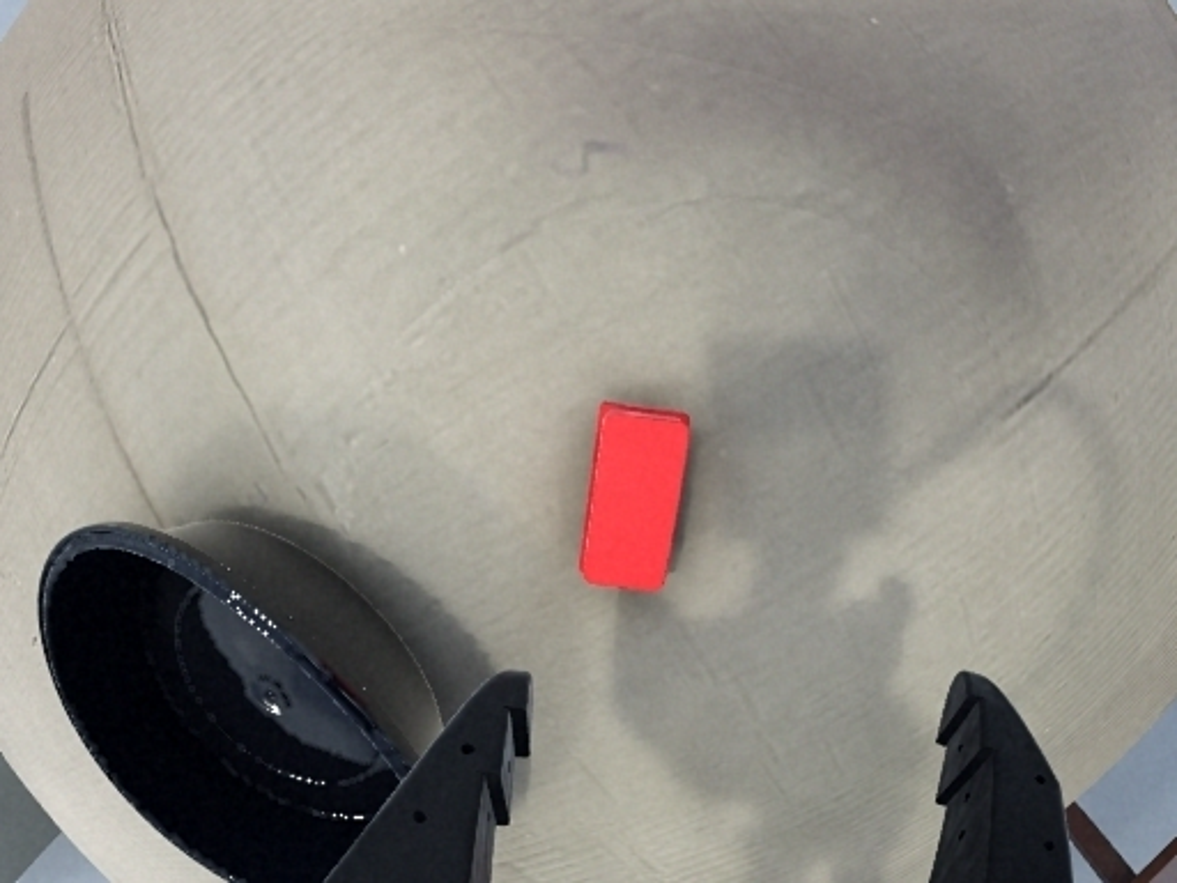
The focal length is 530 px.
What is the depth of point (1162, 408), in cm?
11.1
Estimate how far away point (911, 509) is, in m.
0.120
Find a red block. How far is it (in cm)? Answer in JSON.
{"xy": [640, 543], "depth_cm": 10.7}
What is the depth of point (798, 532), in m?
0.122
